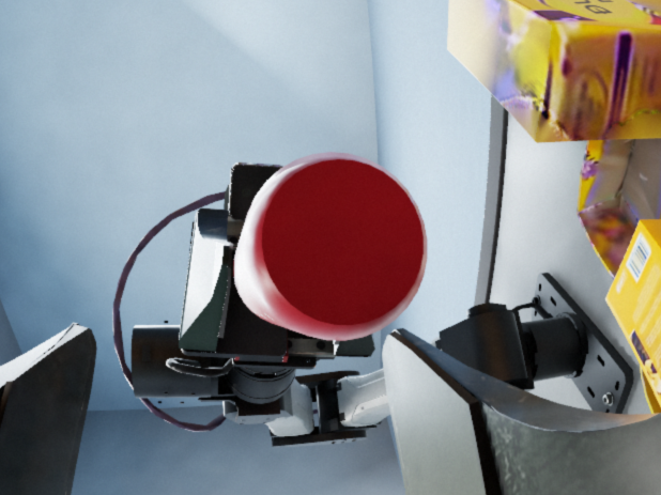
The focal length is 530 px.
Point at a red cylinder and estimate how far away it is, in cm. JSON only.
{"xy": [370, 260], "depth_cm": 14.8}
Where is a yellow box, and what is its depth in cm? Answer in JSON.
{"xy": [520, 24], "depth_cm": 16.7}
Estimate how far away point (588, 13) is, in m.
0.153
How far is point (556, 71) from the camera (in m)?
0.154
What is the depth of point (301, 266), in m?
0.146
